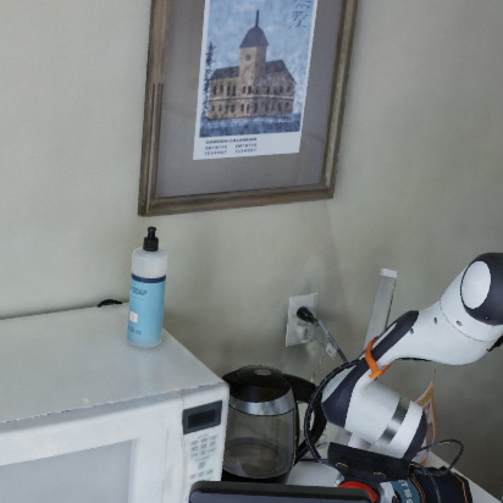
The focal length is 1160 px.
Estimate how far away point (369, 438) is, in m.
1.938
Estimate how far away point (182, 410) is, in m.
1.903
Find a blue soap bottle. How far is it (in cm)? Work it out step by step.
Position in the image: (145, 326)
Edges: (143, 347), (150, 251)
Apparent size = √((150 − 143)² + (347 − 251)²) = 96 px
Real size ≈ 17.6 cm
Depth = focal length × real size ÷ apparent size = 1160 × 17.6 ÷ 96 = 212.7 cm
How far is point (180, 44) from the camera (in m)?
2.118
